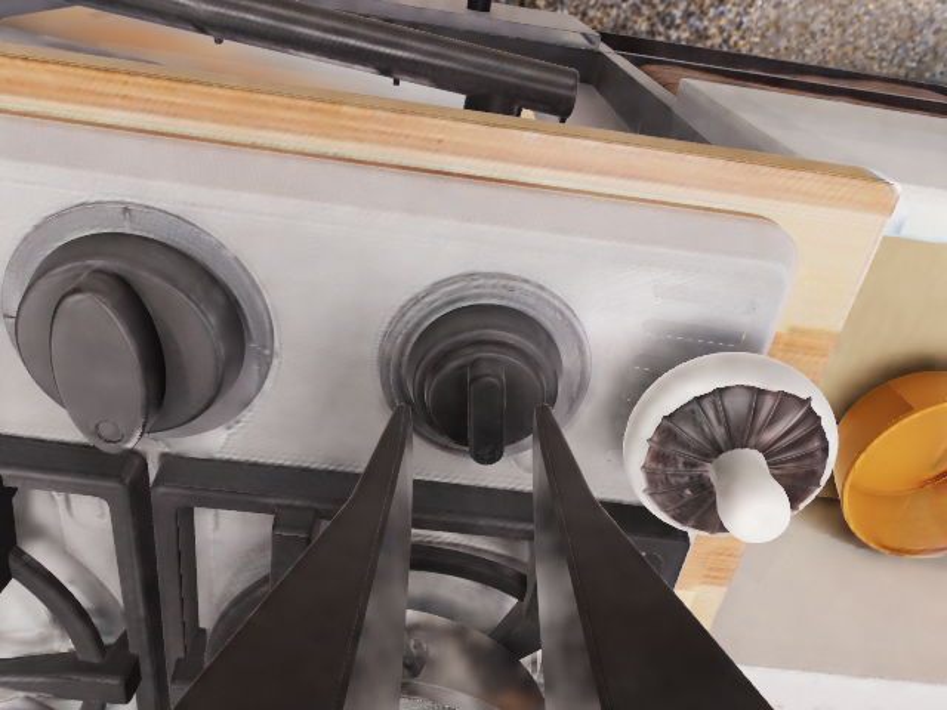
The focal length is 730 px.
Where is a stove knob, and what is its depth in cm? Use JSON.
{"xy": [463, 398], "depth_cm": 15.9}
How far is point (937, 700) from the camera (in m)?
0.250
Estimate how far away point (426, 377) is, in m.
0.161
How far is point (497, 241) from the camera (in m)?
0.157
